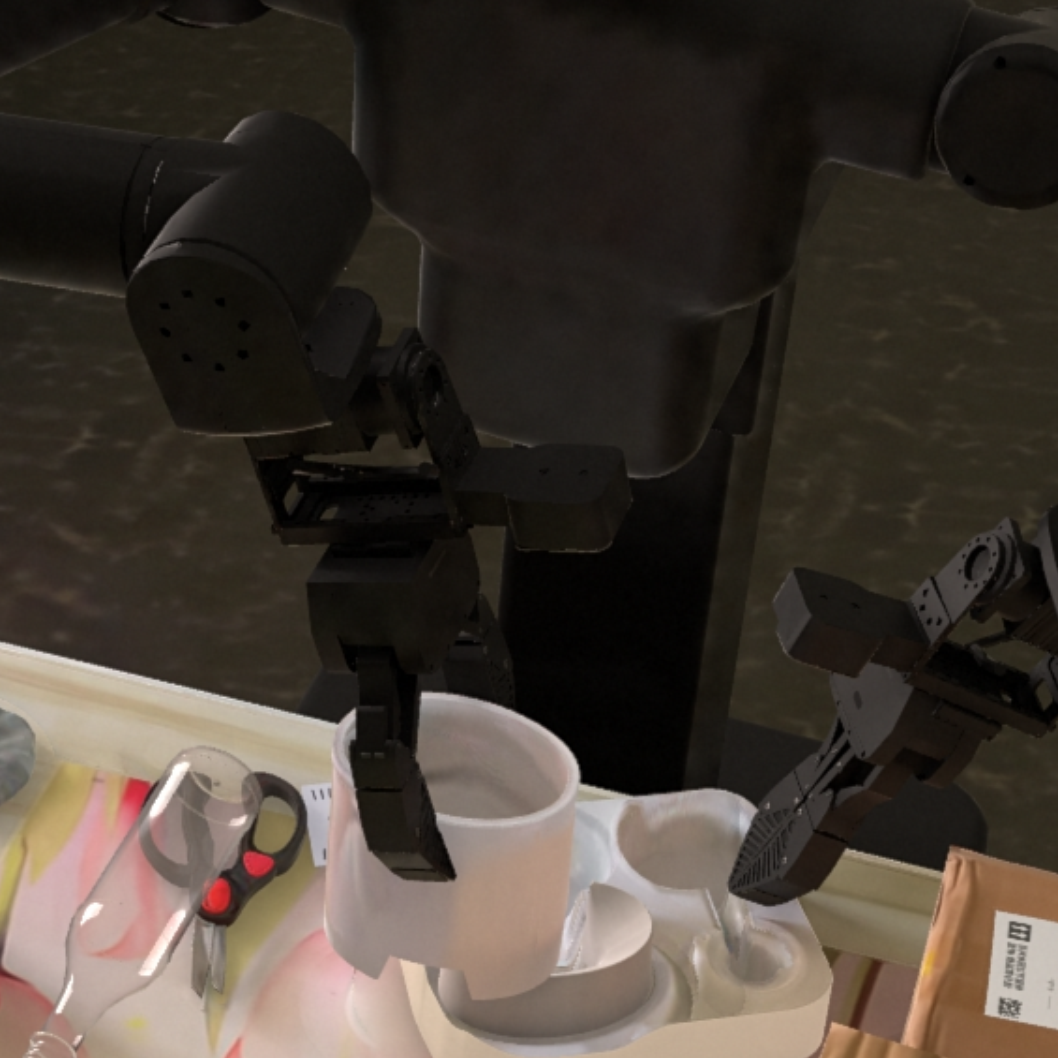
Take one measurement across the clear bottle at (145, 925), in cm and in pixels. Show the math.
Real span ≈ 5.6 cm
Edge pixels: (91, 891), (177, 945)
Span in pixels = sqrt((177 - 91)^2 + (945 - 891)^2) = 102 px
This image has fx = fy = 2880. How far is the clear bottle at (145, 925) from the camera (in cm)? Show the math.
Depth = focal length * real span / span in pixels = 2880 * 5.6 / 102 = 158.1 cm
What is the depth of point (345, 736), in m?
1.445
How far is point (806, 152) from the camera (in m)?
1.500
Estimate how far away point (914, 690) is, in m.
1.517
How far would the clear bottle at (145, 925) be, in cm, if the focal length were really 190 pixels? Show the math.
Depth = focal length * real span / span in pixels = 190 * 5.6 / 102 = 10.4 cm
